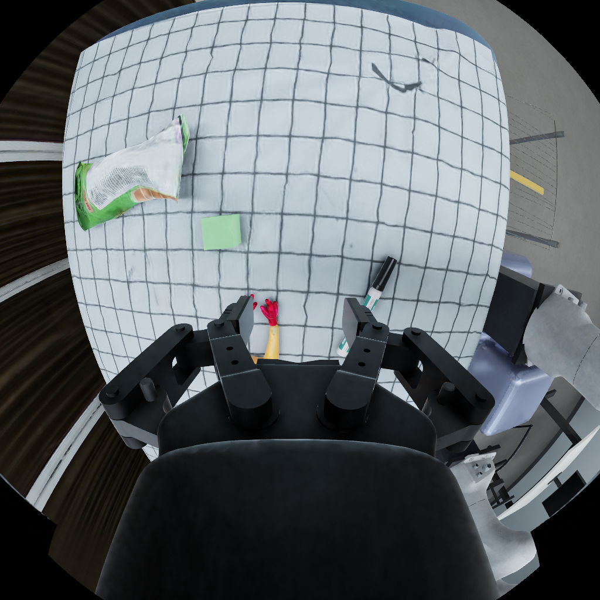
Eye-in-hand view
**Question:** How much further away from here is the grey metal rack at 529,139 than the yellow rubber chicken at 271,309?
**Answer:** 10.5 centimetres.

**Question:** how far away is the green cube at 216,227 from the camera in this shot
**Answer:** 24.4 centimetres.

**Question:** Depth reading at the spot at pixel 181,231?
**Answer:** 28.0 centimetres.

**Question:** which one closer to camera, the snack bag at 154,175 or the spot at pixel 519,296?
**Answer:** The snack bag at 154,175.

